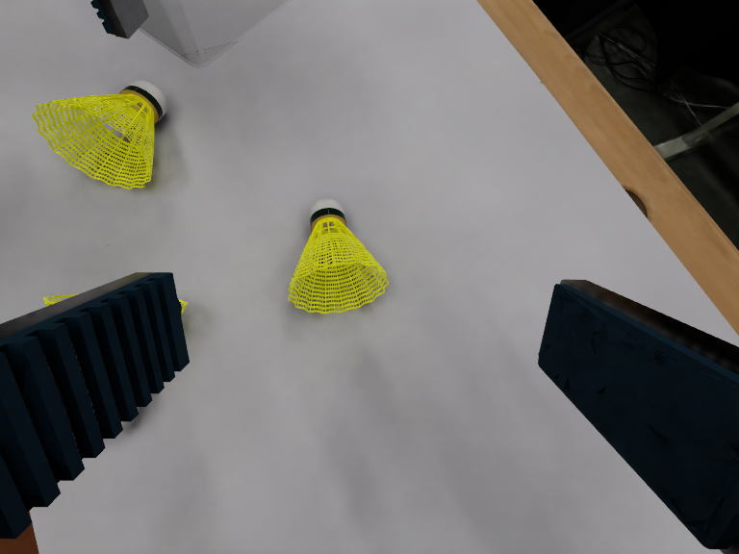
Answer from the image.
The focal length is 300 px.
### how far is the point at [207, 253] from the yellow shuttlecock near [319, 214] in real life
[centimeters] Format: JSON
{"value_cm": 9.0}

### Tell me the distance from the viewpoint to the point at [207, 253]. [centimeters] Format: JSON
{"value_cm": 22.3}

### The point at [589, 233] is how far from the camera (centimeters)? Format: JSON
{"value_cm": 26.7}

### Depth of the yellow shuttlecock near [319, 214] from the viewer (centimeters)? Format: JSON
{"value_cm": 21.3}

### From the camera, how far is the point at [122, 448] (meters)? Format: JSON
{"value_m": 0.184}

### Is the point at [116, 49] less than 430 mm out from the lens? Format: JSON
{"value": true}

